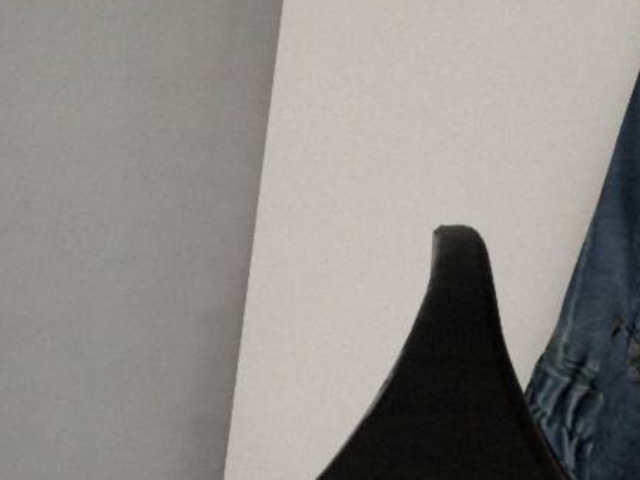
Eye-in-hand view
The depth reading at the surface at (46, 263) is fifty-three centimetres.
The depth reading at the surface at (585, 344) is twenty-seven centimetres.
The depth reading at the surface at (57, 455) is fifty-seven centimetres.
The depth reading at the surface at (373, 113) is forty-four centimetres.
